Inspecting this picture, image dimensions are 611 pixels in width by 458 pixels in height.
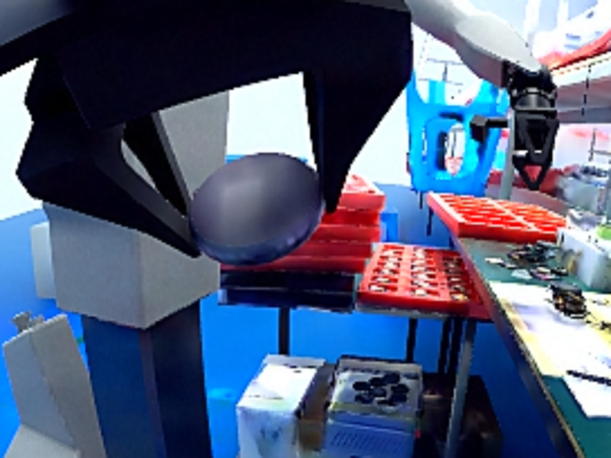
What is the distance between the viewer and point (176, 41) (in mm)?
94

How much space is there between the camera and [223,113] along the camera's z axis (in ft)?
2.069

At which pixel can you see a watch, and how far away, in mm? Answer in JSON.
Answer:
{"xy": [257, 227], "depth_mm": 157}

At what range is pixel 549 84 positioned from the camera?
0.784 m

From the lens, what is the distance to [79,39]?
0.285 ft

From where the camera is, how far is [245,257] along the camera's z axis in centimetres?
15.4

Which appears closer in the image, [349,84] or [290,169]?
[349,84]

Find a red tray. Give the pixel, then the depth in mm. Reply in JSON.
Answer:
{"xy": [522, 232], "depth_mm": 1049}

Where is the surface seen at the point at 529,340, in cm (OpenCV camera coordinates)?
(24.3, 11.8, 51.0)

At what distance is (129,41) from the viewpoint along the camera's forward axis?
0.091 m

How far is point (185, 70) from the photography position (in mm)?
99

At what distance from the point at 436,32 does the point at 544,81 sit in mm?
233

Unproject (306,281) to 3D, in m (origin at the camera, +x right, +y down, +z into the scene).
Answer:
(0.002, 0.110, 1.071)

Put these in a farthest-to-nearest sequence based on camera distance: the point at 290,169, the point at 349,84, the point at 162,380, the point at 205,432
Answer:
the point at 205,432, the point at 162,380, the point at 290,169, the point at 349,84

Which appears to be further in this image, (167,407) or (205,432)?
(205,432)

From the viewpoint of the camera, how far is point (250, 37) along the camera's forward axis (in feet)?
0.320

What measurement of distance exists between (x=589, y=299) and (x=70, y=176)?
0.733 meters

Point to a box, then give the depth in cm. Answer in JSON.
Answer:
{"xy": [344, 378], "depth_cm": 133.9}

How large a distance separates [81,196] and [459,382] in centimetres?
110.9

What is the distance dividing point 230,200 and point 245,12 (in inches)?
3.17
